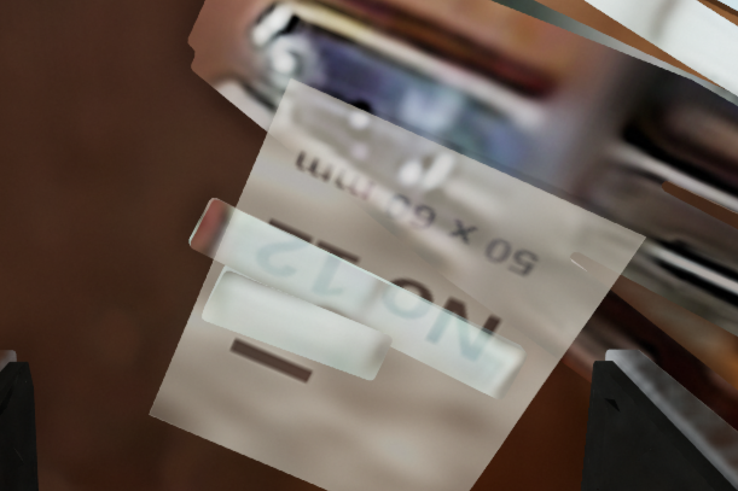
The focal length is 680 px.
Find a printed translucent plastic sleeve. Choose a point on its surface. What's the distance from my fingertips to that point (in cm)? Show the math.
Where the fingertips would meet: pixel (311, 447), depth ≈ 8.4 cm
Printed translucent plastic sleeve: pixel (359, 228), depth ≈ 9.2 cm
Forward = object depth − fingertip depth = 9.2 − 8.4 = 0.8 cm
Right of the fingertips ≈ 0.7 cm
Down from the fingertips ≈ -2.6 cm
Distance = √(forward² + right² + down²) = √(0.8² + 0.7² + (-2.6)²) = 2.8 cm
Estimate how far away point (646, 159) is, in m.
0.093
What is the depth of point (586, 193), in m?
0.094
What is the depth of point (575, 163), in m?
0.093
